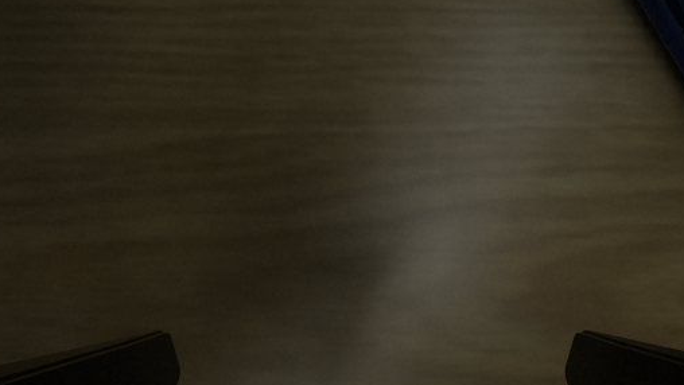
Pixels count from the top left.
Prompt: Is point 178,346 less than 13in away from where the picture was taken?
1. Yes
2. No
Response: 1

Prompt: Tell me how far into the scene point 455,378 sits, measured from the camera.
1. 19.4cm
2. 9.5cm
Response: 1

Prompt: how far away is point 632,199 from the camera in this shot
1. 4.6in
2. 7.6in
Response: 2

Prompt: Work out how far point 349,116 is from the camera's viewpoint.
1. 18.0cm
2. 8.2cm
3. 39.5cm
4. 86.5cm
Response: 1

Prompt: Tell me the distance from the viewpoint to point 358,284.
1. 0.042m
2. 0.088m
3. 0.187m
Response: 3

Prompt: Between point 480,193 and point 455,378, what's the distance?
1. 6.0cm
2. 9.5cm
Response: 1

